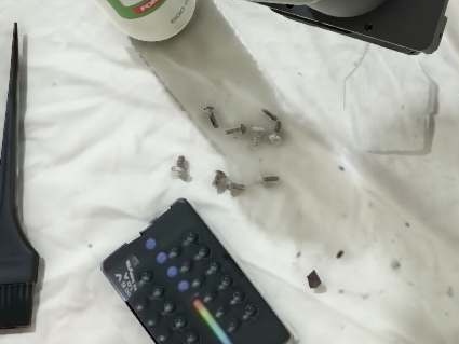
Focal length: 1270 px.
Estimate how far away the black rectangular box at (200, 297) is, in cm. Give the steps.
True size ~ 7.1 cm
Edge pixels: (150, 337), (241, 266)
Size in the image = sqrt((241 - 150)**2 + (337 - 266)**2) = 115 px
Distance = focal length * true size / size in the image = 1270 * 7.1 / 115 = 78.4 cm
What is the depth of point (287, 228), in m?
0.823
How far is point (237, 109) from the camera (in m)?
0.857
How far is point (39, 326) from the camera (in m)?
0.828
